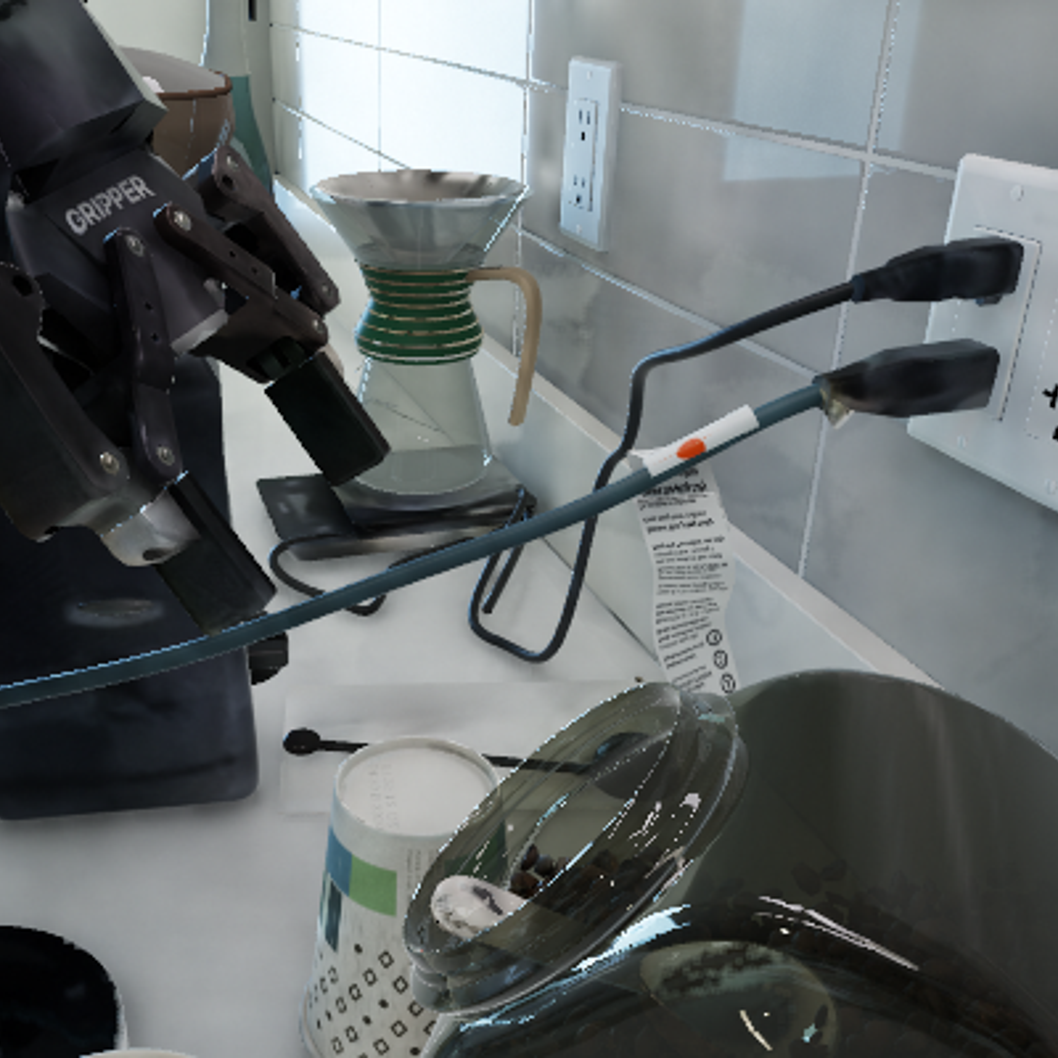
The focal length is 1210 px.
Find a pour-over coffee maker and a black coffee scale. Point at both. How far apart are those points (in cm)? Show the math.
Pour-over coffee maker: at (411, 302), depth ≈ 84.2 cm
Black coffee scale: at (403, 522), depth ≈ 85.5 cm
Difference across the image ≈ 15.2 cm
Depth difference = 85.5 - 84.2 = 1.3 cm
Straight-line distance = √(difference across the image² + depth difference²) = √(15.2² + 1.3²) = 15.3 cm
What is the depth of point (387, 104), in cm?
122.3
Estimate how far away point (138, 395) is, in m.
0.29
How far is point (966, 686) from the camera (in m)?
0.50
